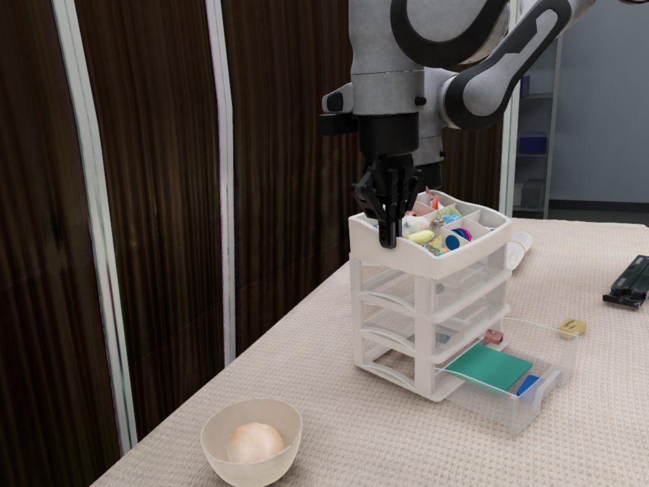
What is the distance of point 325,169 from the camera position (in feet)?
5.09

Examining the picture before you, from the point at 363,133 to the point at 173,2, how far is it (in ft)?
2.73

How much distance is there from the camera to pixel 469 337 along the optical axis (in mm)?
720

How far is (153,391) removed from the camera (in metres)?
1.29

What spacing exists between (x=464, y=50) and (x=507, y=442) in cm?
45.7

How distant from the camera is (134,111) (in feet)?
3.59

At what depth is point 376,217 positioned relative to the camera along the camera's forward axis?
63.6 cm

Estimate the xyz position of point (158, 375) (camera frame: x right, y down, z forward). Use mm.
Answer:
(-431, 341, 1305)

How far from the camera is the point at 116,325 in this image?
1.11m

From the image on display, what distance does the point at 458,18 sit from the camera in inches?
17.48

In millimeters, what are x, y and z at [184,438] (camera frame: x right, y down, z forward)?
(-184, 256, 661)

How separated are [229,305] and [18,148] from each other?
35.98 inches

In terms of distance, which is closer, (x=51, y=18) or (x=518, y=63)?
(x=518, y=63)

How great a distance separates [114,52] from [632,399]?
109.7cm

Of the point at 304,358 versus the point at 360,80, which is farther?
the point at 304,358

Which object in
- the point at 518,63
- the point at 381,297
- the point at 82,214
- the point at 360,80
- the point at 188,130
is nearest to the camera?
the point at 360,80

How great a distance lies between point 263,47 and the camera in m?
1.39
